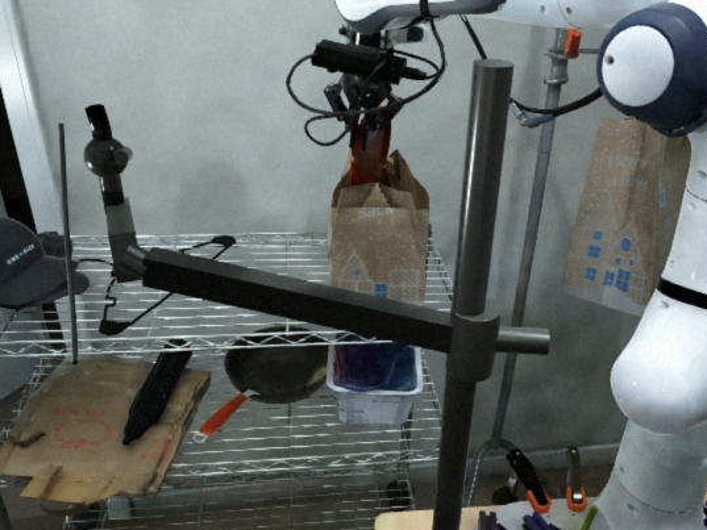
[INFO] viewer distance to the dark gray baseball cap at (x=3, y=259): 1.2 m.
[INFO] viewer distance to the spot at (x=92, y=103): 1.4 m.
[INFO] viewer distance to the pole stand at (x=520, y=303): 1.6 m.
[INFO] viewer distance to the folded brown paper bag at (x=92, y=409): 1.4 m.
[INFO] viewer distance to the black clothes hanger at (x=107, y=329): 1.1 m.
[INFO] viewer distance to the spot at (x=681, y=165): 1.2 m.
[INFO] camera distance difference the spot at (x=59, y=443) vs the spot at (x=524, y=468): 0.3 m.
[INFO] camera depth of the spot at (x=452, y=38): 1.5 m.
